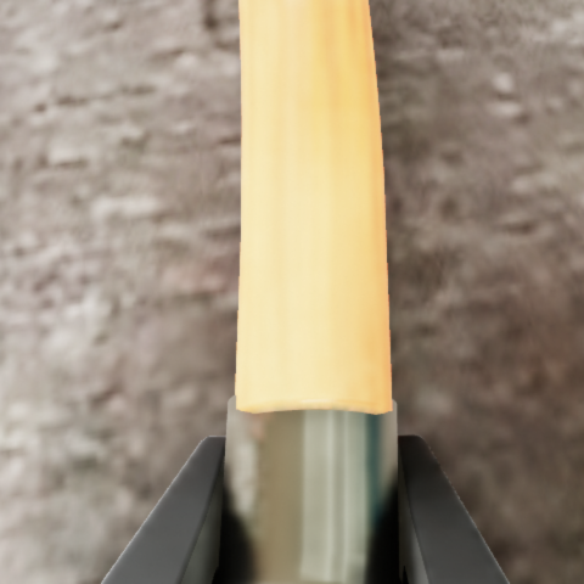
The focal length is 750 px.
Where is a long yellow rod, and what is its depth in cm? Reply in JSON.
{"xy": [329, 72], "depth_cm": 8.8}
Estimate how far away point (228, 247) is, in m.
0.124
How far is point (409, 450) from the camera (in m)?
0.087
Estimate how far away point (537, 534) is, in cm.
10.9
